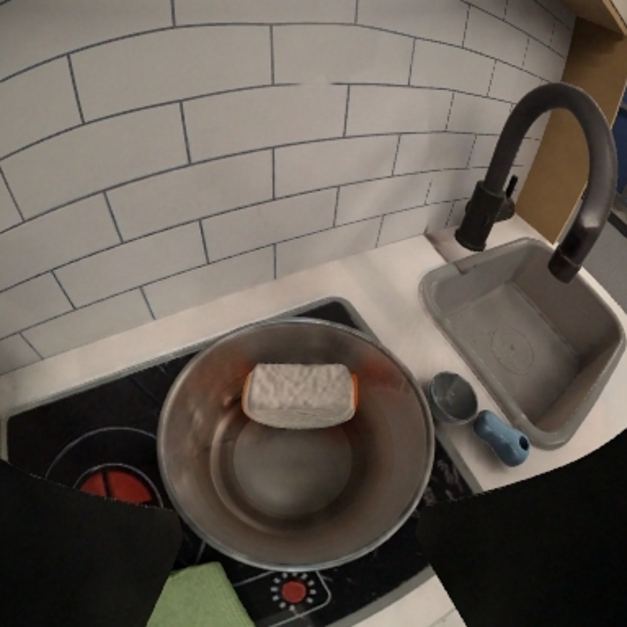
Would the tool's pointing direction hit within 3 cm of the silver metal bowl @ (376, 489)?
(1) No (2) Yes

(1) No

Does the TCP fall short of the silver metal bowl after 2.7 cm along its heading?
(1) No (2) Yes

(2) Yes

Estimate how far the blue handled spoon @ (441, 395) sits to the left or right of the gripper tips.
(1) 9.9 cm left (2) 9.9 cm right

(2) 9.9 cm right

Along the approach axis only, how far from the fingertips to the blue handled spoon?
(1) 11.4 cm (2) 1.4 cm (3) 5.6 cm (4) 2.8 cm

(1) 11.4 cm

